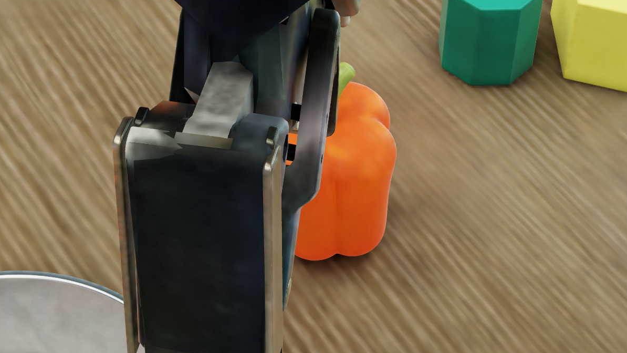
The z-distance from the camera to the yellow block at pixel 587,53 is 55.9 cm.
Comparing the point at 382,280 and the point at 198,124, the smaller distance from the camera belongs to the point at 198,124.
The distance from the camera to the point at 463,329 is 49.1 cm.
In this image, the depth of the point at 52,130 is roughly 55.2 cm.
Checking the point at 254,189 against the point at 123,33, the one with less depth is the point at 254,189.
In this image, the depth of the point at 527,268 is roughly 50.9 cm.
